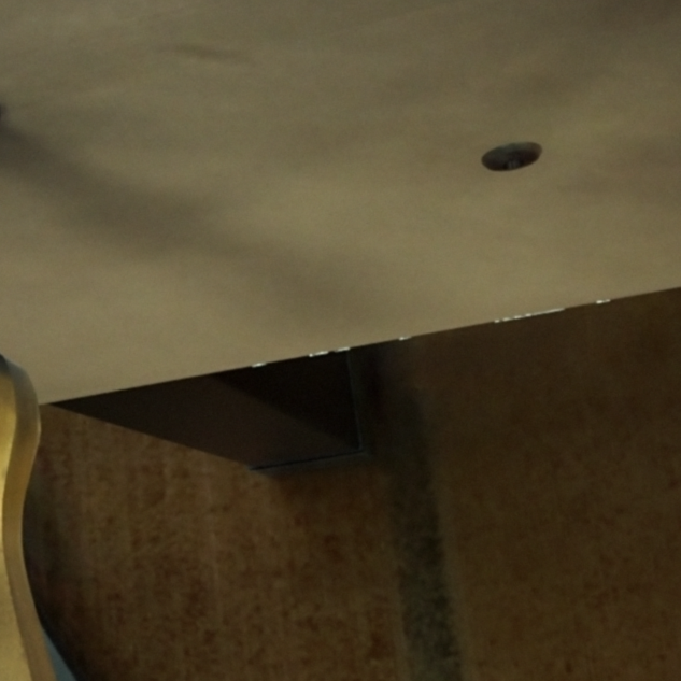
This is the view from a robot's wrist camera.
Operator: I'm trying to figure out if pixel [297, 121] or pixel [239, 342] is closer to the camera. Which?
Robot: Pixel [297, 121].
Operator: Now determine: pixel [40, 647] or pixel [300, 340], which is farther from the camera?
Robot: Pixel [300, 340].
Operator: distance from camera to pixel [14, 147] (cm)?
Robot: Roughly 22.9 cm.
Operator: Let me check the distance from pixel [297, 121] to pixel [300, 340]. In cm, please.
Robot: Roughly 19.7 cm.
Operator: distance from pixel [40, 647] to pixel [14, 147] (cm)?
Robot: Roughly 10.1 cm.
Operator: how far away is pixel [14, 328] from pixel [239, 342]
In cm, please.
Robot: Roughly 8.9 cm.
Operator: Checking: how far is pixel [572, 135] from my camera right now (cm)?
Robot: Roughly 26.4 cm.
